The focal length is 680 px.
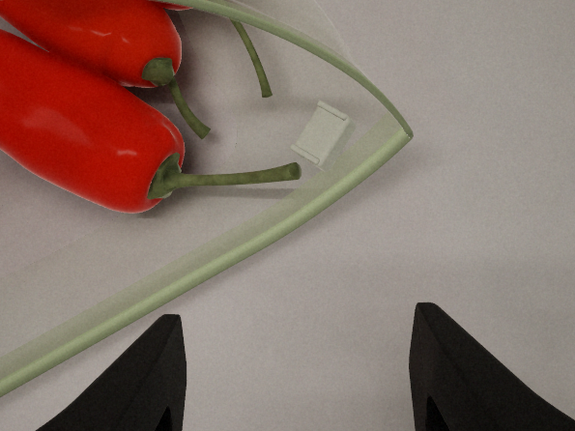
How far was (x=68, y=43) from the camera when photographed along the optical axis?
0.748ft

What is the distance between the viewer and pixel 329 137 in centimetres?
19.0

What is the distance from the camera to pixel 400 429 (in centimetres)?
22.8

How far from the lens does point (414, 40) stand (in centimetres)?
27.0

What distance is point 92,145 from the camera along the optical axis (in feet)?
0.72

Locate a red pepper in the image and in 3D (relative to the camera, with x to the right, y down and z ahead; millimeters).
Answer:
[67, 130], at (-71, -27, 221)

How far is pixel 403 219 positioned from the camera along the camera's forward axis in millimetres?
249

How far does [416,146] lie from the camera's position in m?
0.26

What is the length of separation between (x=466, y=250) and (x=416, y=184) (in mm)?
31

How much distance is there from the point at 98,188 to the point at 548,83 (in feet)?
0.57

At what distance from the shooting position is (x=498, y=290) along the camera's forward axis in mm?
241

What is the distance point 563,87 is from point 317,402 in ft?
0.50

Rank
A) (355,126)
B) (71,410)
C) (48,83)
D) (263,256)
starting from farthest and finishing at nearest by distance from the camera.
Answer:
(263,256), (48,83), (355,126), (71,410)

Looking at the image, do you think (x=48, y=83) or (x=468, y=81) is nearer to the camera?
(x=48, y=83)

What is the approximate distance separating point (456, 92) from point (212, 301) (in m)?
0.12

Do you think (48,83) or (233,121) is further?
(233,121)

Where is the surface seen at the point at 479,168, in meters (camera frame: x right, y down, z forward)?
(0.072, -0.018, 0.254)

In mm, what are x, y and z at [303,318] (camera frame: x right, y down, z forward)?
(6, 36, 239)
